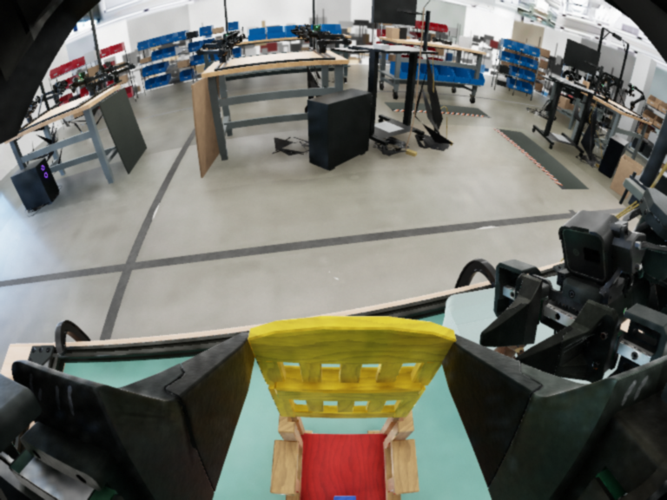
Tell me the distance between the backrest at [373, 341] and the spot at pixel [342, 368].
23 millimetres

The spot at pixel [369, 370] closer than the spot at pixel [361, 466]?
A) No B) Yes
B) Yes

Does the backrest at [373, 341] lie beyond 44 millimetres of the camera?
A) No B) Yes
B) Yes

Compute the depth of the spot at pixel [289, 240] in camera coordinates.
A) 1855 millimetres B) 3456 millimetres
A) 1855 millimetres

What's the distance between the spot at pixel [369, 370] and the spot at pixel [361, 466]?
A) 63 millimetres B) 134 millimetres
B) 134 millimetres

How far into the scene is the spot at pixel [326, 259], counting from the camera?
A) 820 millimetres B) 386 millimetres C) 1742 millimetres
C) 1742 millimetres

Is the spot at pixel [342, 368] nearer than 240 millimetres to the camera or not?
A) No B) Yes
B) Yes

